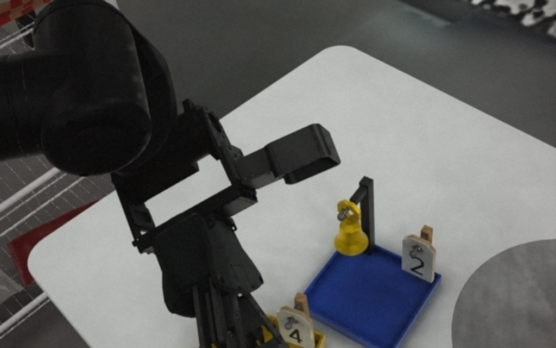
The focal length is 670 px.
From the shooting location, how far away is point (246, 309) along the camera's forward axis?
534 millimetres

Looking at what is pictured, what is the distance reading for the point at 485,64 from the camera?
85.34 inches

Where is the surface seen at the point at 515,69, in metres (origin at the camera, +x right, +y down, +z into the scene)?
(0.756, -0.332, 2.131)

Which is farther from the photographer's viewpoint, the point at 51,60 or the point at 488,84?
the point at 488,84

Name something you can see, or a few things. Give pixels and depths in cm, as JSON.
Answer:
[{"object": "bell", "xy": [352, 244], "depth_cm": 71.6}]

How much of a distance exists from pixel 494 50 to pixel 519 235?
5.109ft

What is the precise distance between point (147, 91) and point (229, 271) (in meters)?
0.164

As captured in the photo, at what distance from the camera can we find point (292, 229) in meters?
0.840

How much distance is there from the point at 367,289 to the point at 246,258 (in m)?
0.247

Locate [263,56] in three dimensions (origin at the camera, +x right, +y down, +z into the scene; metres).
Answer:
(-0.050, -0.412, 2.341)

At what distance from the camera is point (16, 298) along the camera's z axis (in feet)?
5.739

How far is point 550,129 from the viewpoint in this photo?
1930mm

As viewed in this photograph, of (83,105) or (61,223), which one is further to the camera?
(61,223)

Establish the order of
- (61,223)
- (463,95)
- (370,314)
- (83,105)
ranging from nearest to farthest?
(83,105) → (370,314) → (61,223) → (463,95)

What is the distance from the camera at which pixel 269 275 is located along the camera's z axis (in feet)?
2.609

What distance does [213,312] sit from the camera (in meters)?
0.491

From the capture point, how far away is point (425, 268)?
27.96 inches

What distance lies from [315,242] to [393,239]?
0.312ft
